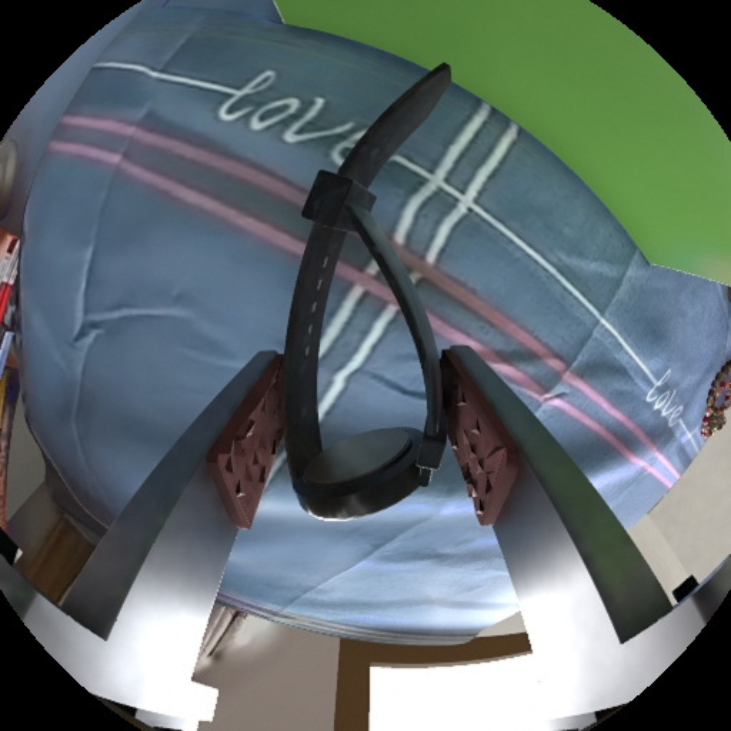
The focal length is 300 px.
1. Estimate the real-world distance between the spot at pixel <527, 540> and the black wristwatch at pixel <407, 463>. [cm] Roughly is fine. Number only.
3
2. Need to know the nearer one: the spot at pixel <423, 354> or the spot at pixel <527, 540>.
spot at pixel <527, 540>
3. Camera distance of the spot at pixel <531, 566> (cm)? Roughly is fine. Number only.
3
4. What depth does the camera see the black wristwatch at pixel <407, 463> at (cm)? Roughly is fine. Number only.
6
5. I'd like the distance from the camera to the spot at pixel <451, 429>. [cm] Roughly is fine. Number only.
6
